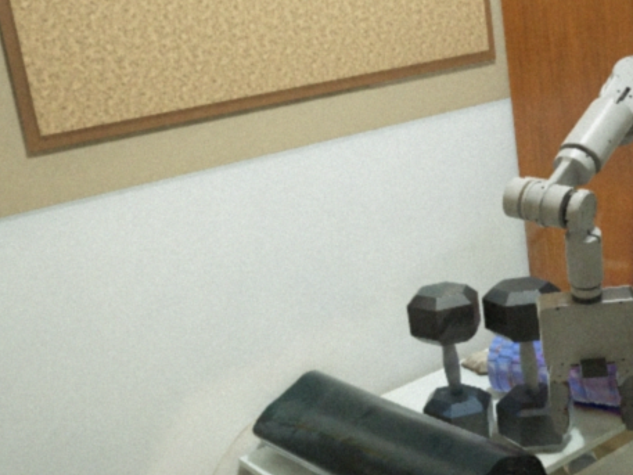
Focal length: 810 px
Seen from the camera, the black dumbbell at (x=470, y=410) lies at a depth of 1.7 m.
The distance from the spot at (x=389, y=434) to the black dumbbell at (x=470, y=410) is 0.2 m.
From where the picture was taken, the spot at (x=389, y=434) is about 1.5 m away.
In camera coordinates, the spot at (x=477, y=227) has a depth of 2.1 m.
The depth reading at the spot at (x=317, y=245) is 1.8 m.
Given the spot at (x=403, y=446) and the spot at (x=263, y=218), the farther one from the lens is the spot at (x=263, y=218).
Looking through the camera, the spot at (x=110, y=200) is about 1.6 m away.
